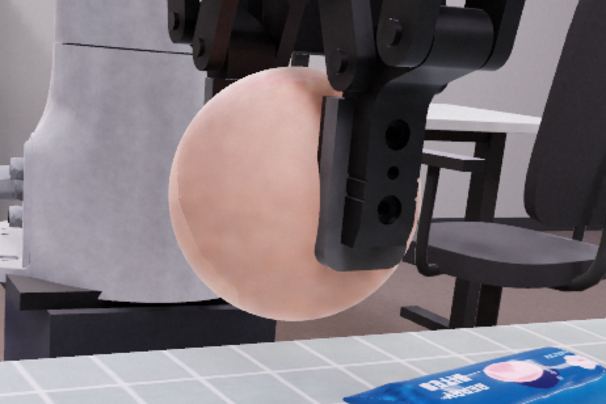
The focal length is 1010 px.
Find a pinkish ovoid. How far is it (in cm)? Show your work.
Location: (262, 171)
Opposite edges: (231, 84), (311, 319)
Size in the image = √((311 - 231)² + (319 - 84)²) = 248 px
Real size ≈ 5.9 cm
Distance = focal length × real size / size in the image = 1010 × 5.9 / 248 = 24.0 cm
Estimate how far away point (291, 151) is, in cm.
22.2
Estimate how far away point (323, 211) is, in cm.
22.1
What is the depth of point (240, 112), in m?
0.23
